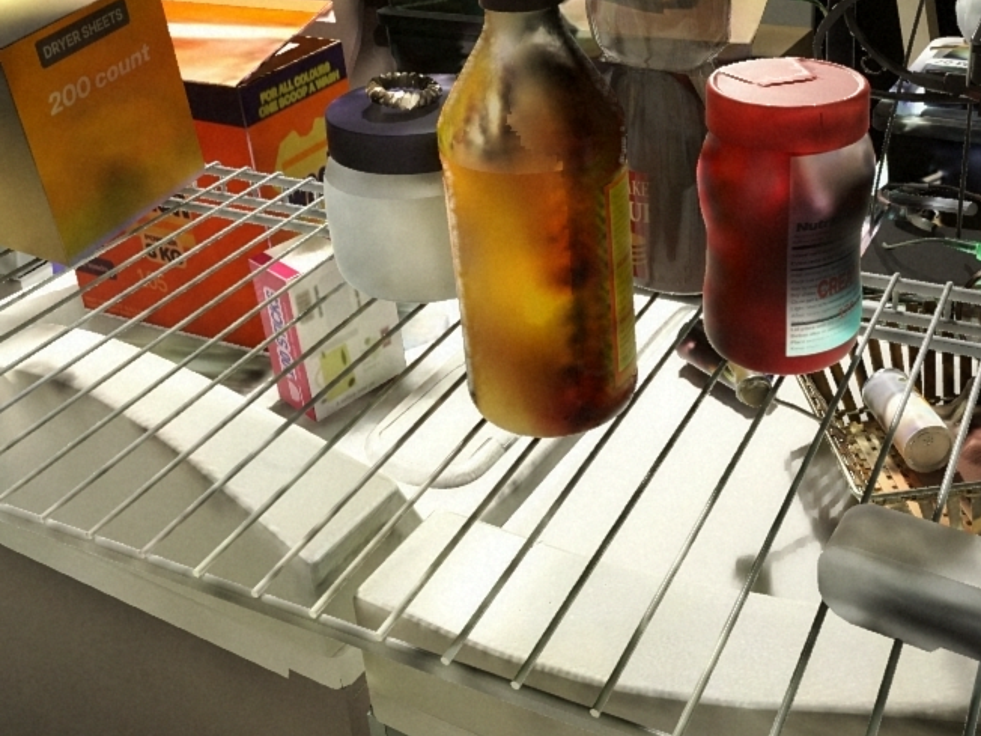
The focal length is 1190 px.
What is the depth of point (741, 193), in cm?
44.9
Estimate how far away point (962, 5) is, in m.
1.215
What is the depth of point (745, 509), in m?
0.905
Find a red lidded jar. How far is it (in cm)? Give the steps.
Location: (771, 220)
Edge pixels: (707, 253), (860, 253)
Apparent size = 860 - 707 = 153 px
Real size: about 6.1 cm
Depth = focal length * real size / apparent size = 1190 * 6.1 / 153 = 47.4 cm
